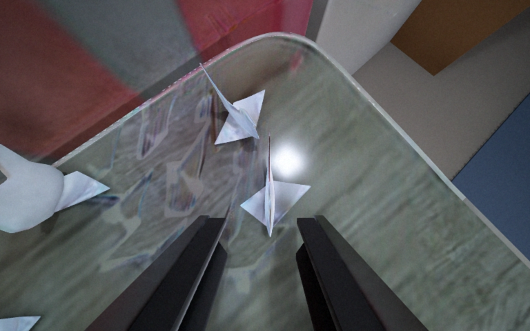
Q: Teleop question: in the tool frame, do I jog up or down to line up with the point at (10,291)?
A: down
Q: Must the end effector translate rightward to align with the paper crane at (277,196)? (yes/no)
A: yes
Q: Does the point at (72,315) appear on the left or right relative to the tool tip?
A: left
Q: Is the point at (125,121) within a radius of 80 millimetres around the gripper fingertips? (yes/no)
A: no
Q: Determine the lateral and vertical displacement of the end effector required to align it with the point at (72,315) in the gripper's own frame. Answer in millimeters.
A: left 120 millimetres / down 66 millimetres
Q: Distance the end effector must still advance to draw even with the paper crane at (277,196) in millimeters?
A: about 45 millimetres
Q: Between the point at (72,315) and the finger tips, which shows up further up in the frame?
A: the finger tips
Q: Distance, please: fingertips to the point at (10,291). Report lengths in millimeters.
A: about 175 millimetres
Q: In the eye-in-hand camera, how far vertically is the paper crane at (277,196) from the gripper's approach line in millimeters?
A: up 4 millimetres
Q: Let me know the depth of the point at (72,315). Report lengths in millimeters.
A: about 110 millimetres
